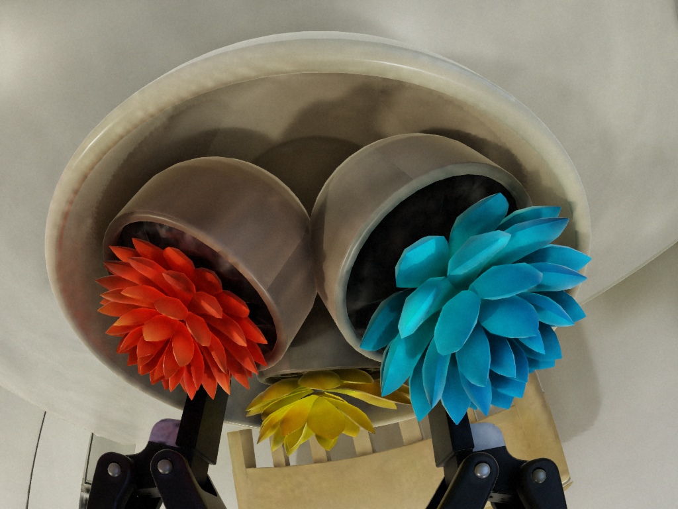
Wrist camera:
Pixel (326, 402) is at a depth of 10.7 centimetres.
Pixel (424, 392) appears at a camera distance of 6.3 centimetres.
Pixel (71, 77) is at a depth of 8.2 centimetres.
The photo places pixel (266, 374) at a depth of 10.3 centimetres.
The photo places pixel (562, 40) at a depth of 8.6 centimetres.
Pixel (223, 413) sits 10.7 centimetres from the camera.
